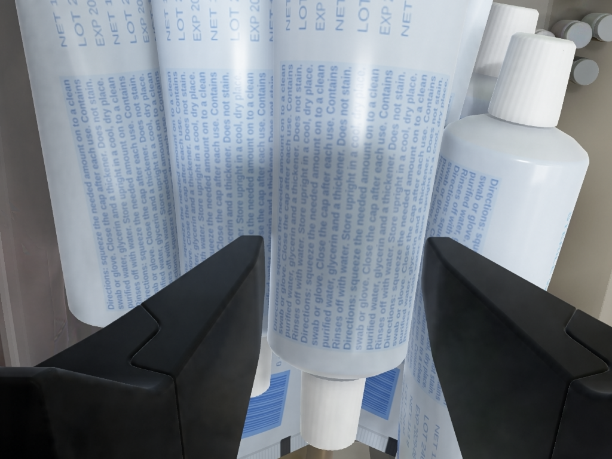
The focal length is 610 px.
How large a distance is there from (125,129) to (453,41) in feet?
0.28

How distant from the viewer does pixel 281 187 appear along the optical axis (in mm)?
147

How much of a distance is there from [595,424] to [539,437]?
12 millimetres

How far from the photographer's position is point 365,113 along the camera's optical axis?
136 mm

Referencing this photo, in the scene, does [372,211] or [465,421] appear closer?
[465,421]

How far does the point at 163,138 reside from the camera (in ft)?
0.56

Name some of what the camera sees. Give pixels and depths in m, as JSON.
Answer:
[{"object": "white tube", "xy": [326, 57], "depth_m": 0.137}]

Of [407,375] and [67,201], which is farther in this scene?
[407,375]

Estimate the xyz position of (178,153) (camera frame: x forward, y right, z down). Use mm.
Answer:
(163, -34, -20)

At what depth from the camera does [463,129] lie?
0.15 metres

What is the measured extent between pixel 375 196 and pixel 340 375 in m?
0.04

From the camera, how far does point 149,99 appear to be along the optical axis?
16.3 centimetres

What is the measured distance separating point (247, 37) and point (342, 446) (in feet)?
0.35

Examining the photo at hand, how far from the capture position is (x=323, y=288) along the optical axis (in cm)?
14.1

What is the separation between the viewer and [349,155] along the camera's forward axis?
0.14 meters

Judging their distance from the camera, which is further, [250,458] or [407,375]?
[250,458]

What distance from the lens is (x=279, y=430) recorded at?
0.24 metres

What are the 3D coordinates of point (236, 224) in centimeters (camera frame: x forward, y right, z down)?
(16.1, -1.8, -0.1)
